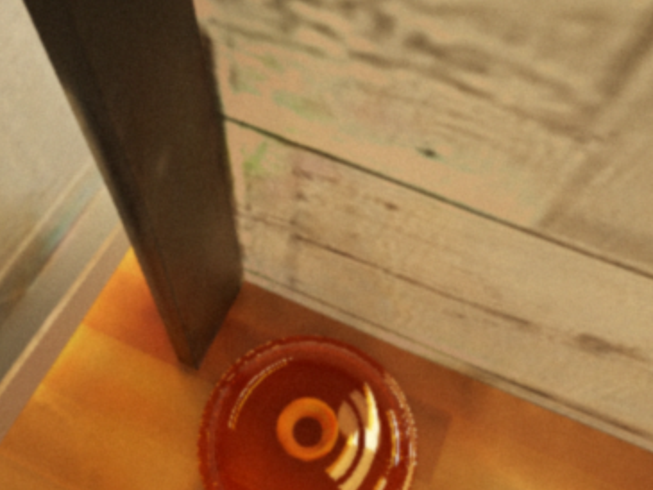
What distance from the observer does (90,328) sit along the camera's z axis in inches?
10.68

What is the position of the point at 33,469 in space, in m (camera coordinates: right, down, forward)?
(-0.116, 0.089, 0.244)

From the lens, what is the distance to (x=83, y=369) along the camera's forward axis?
0.263 meters

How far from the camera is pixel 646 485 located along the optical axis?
24.9cm

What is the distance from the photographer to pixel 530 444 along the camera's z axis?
255 millimetres

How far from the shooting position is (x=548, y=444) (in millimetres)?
255

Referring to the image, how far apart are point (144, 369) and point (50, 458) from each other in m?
0.049

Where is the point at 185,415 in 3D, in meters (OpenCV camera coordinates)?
(-0.058, 0.071, 0.255)

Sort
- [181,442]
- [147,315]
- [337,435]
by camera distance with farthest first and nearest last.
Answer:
1. [147,315]
2. [181,442]
3. [337,435]

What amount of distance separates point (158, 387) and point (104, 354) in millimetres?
28

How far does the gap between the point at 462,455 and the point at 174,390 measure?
121 mm

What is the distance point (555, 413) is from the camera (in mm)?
261

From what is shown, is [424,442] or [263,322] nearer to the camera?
[424,442]

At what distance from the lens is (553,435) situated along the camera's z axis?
0.257 metres

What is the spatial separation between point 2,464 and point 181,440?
7.1cm

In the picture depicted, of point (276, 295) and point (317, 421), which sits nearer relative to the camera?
point (317, 421)

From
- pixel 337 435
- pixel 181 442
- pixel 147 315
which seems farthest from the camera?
pixel 147 315

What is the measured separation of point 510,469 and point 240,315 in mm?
128

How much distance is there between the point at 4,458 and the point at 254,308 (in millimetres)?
117

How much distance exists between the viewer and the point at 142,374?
0.861ft

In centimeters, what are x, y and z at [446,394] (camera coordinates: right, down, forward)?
(5.0, 6.3, 26.3)

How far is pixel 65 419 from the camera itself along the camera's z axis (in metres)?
0.253
